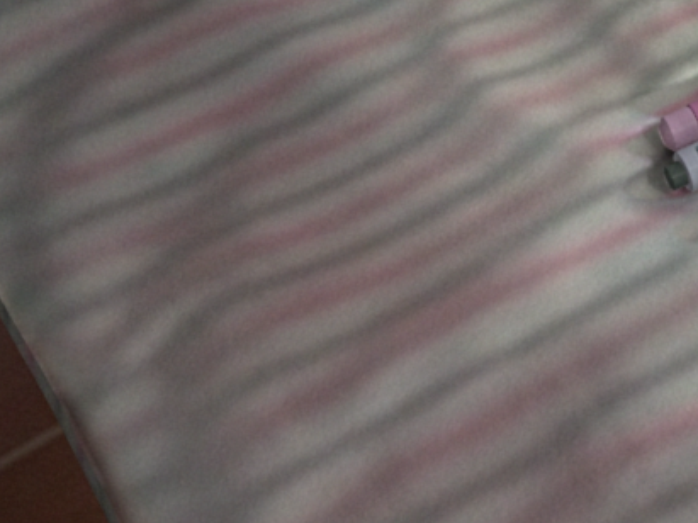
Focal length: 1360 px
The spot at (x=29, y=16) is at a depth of 16 inches.
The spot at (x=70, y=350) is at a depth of 13 inches.
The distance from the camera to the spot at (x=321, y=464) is 11 inches.
